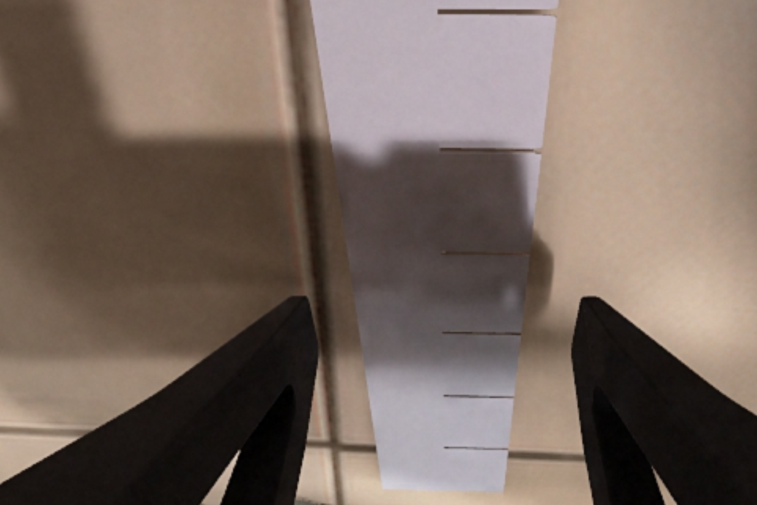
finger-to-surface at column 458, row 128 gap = 0.034 m
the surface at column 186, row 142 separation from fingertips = 0.053 m
